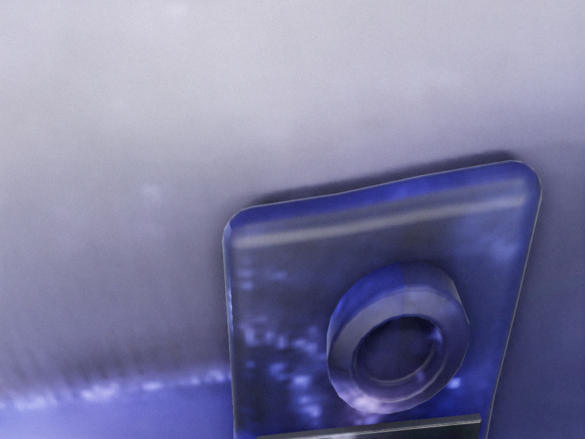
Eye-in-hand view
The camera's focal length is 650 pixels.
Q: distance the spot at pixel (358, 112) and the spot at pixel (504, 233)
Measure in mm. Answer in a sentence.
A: The spot at pixel (504, 233) lies at a distance from the spot at pixel (358, 112) of about 32 mm.
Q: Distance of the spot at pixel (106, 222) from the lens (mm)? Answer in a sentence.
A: The spot at pixel (106, 222) lies at roughly 125 mm from the camera.
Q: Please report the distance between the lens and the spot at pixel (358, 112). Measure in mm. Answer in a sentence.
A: The spot at pixel (358, 112) appears at a camera distance of 113 mm.
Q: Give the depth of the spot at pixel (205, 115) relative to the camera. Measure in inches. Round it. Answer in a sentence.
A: The camera is separated from the spot at pixel (205, 115) by 5 in.
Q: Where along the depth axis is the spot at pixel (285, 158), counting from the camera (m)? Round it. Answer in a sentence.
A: The spot at pixel (285, 158) appears at a camera distance of 0.12 m.
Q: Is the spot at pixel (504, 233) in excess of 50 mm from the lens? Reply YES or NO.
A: YES.
